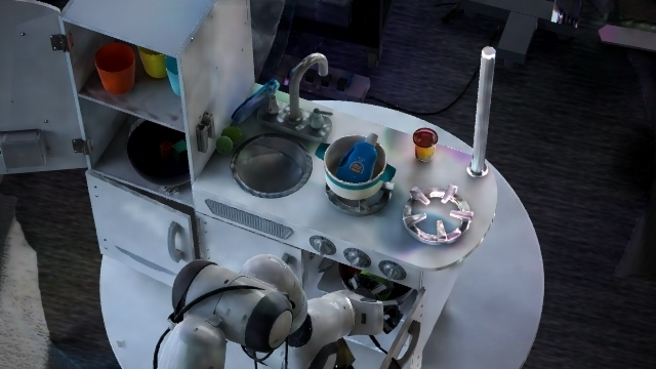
- lens-to-orange-red cup located at (113, 66) distance (m): 3.25
- line length pixel (194, 206) to the orange-red cup located at (113, 66) (m): 0.34
- depth at the sink basin located at (254, 168) (m): 3.39
- Euclidean the sink basin located at (254, 168)–pixel (365, 295) (m): 0.38
- viewer distance to pixel (368, 187) (m): 3.21
- camera depth of pixel (277, 179) (m): 3.39
- estimated depth of pixel (396, 171) (m): 3.32
- measured distance pixel (396, 171) to pixel (302, 228) (m): 0.23
